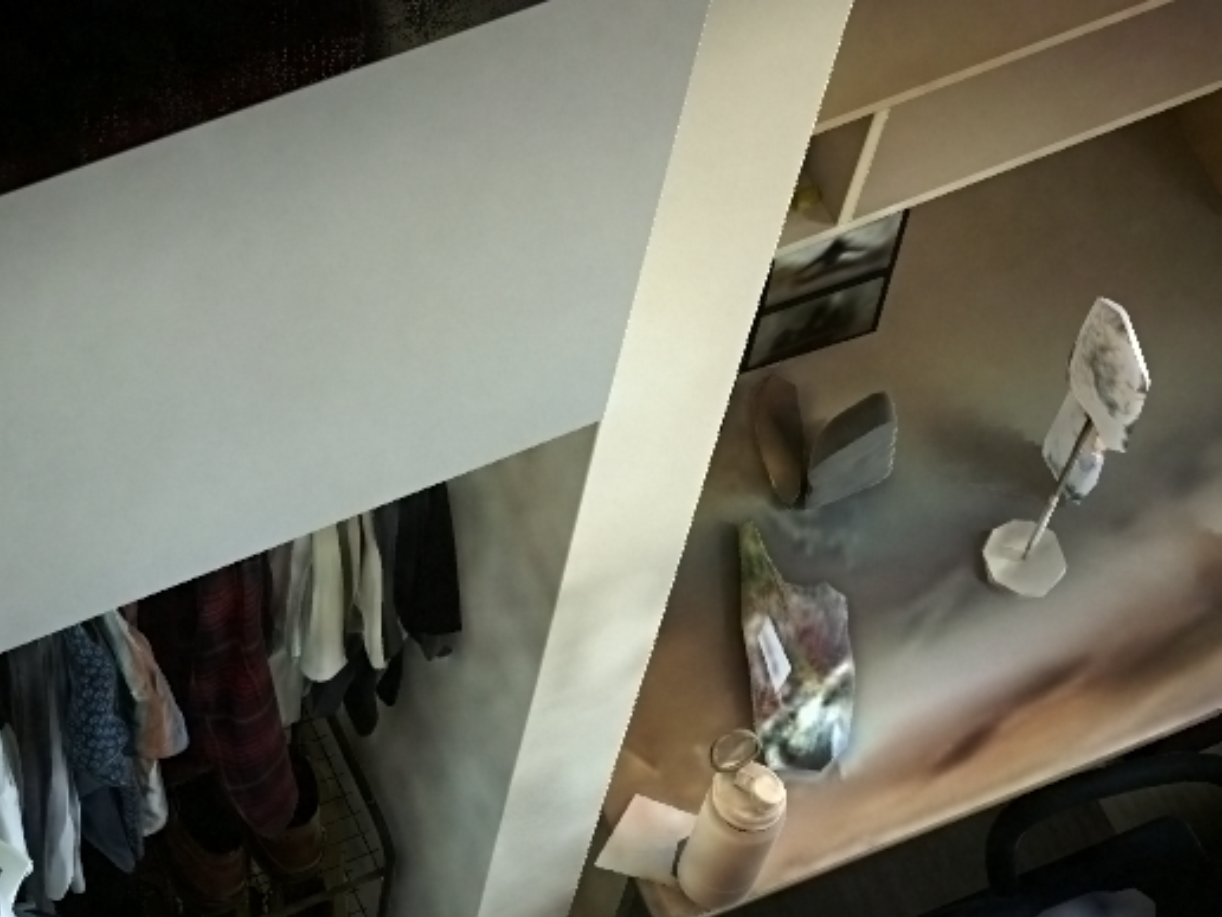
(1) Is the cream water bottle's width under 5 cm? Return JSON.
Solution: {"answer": false}
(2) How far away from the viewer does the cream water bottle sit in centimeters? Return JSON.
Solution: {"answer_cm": 424}
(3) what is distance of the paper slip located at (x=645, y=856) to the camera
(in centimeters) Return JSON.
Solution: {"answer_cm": 444}
